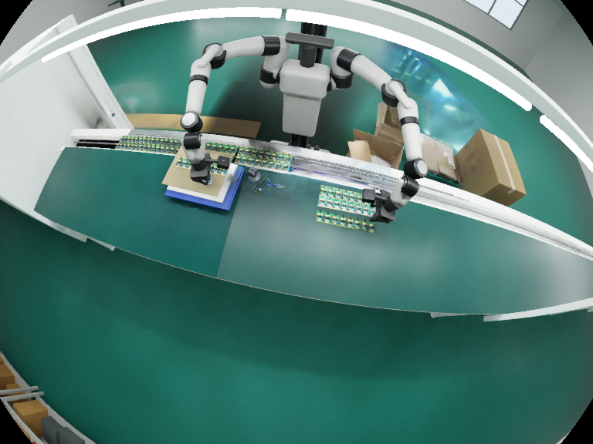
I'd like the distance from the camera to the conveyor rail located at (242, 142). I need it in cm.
Approximately 104.6 centimetres.
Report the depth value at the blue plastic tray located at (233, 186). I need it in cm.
90.8 centimetres from the camera.
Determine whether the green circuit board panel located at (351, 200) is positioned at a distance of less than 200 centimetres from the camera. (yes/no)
yes
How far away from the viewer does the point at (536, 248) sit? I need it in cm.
95.8 centimetres.
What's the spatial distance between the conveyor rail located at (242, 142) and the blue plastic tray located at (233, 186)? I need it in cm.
It comes to 26.6 centimetres.
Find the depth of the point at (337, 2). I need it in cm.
It's roughly 28.4 centimetres from the lens.
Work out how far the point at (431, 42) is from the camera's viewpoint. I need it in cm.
30.5 centimetres or so.
